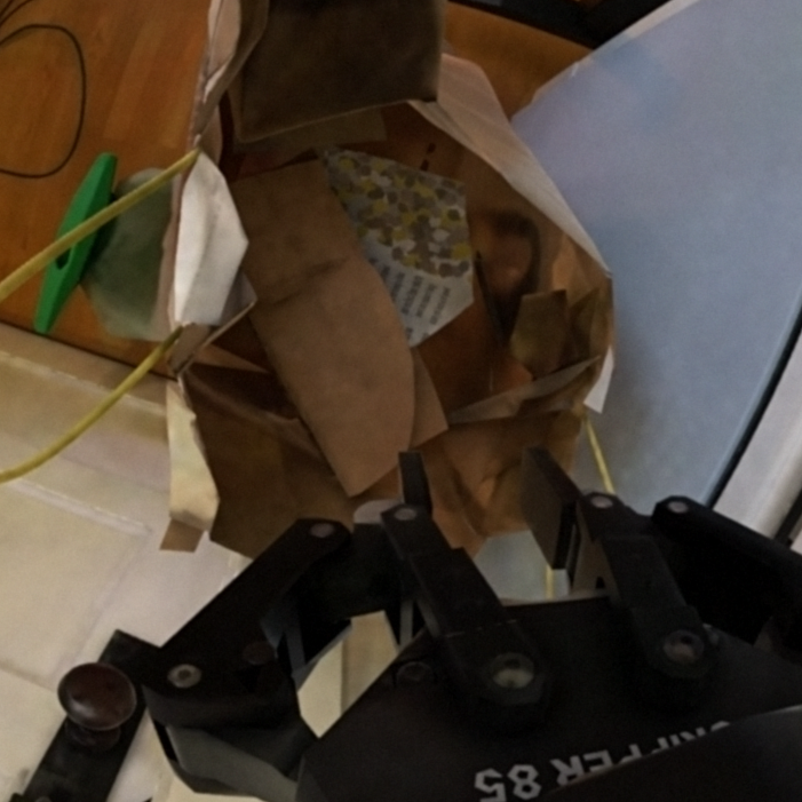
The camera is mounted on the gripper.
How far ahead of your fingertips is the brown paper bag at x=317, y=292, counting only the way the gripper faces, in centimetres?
16.8 cm

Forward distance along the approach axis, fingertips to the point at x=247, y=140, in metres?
0.150 m

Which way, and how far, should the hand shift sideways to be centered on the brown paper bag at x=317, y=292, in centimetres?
5.8 cm to the left

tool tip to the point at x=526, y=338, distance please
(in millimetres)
116 mm

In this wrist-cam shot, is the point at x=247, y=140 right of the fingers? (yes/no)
No

